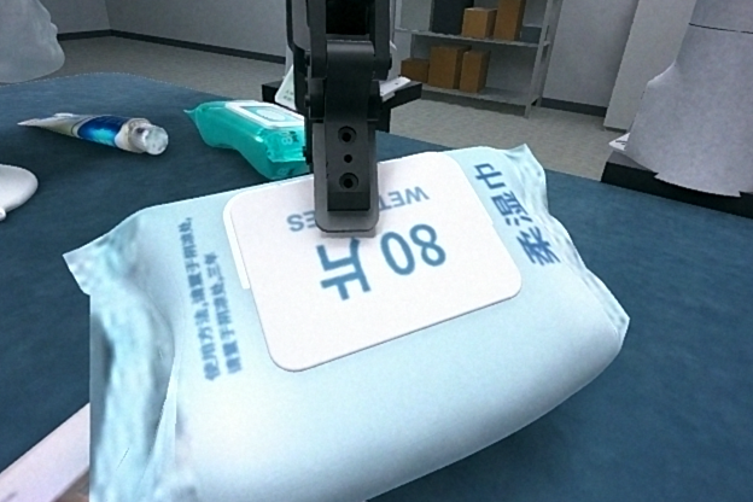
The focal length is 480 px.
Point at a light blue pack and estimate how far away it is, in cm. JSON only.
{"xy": [245, 350], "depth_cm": 14.3}
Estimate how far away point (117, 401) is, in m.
0.149
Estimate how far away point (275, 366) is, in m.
0.141
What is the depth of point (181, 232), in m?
0.165
